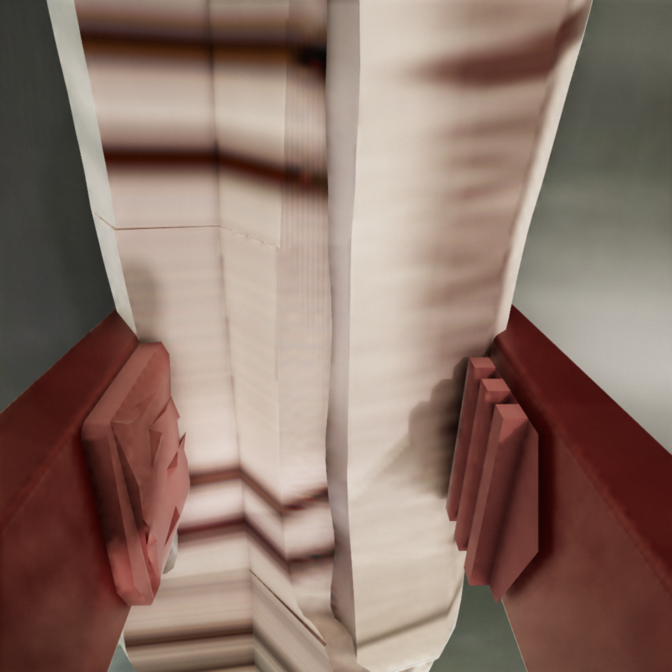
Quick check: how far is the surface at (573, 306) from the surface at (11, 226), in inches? roughly 5.7 in
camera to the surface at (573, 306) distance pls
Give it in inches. roughly 4.8 in
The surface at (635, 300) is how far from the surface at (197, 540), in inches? roughly 4.5 in
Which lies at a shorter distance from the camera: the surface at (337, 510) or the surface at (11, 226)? the surface at (337, 510)
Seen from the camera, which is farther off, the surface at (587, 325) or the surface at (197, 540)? the surface at (587, 325)
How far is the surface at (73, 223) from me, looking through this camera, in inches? roughly 4.9 in
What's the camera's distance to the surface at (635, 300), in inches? roughly 4.7 in
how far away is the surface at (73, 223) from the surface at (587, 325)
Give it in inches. roughly 5.2 in
